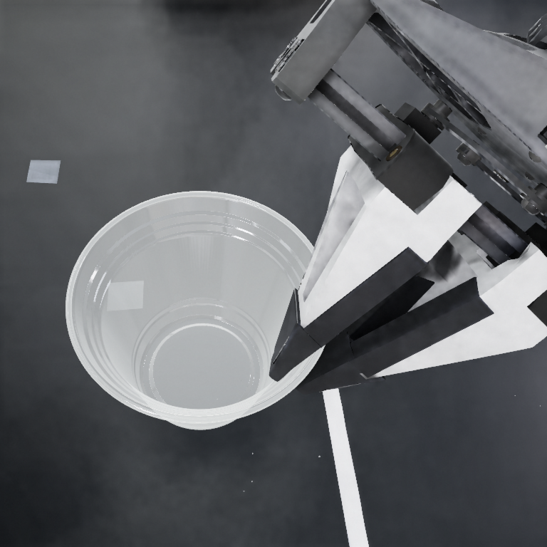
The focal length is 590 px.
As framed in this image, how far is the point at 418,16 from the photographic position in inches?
5.64

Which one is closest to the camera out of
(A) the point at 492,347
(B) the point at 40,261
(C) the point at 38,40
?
(A) the point at 492,347

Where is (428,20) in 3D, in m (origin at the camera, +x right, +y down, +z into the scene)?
(0.038, -0.062, 0.143)

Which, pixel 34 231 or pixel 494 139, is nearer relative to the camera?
pixel 494 139

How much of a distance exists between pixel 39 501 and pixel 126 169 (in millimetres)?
209

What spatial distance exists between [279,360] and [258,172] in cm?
22.2

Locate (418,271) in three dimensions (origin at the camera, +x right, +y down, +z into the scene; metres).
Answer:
(0.041, -0.001, 0.165)

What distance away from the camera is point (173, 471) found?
0.939 ft

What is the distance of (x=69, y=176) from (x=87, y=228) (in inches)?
1.74

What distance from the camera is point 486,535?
0.284m

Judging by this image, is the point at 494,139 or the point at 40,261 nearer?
the point at 494,139

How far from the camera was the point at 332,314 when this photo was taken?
181 millimetres

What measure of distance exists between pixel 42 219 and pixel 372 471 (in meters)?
0.241

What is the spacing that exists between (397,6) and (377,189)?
0.045m

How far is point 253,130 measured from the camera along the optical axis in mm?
419

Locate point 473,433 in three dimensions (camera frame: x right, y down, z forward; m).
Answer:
(0.106, 0.085, 0.312)

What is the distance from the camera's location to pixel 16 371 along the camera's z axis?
30.6 cm

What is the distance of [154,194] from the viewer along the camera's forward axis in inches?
14.91

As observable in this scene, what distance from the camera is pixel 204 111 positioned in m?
0.425

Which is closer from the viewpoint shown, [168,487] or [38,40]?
[168,487]

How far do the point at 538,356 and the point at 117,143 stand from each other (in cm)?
29.9

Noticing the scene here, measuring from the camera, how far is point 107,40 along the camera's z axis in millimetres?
458

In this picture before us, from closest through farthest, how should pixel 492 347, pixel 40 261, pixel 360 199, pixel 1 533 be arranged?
pixel 492 347, pixel 360 199, pixel 1 533, pixel 40 261
